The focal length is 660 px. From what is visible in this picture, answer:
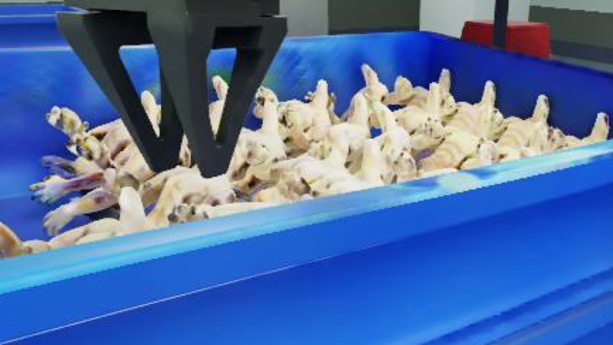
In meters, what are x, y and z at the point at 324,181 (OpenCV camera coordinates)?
(0.016, 0.008, 0.517)

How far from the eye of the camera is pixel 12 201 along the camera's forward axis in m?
0.637

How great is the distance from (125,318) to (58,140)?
15.97 inches

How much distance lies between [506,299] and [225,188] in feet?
0.715

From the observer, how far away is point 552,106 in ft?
2.269

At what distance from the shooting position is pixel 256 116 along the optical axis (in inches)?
29.20

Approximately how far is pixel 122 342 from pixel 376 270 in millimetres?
135

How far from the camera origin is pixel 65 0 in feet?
1.006

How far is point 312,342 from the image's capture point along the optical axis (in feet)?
1.167

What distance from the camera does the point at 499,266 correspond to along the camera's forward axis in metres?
0.419

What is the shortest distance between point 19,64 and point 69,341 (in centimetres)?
40.9

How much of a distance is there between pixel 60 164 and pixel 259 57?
358mm

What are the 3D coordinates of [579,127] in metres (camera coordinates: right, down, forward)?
(0.286, -0.048, 0.664)

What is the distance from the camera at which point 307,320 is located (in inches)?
13.66

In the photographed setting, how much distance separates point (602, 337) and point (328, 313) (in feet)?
0.963

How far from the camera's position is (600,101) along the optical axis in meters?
0.640

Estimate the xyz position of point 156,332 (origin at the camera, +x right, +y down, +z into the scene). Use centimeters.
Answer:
(-6.4, 7.1, 30.0)

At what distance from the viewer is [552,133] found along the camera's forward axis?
59.3 cm
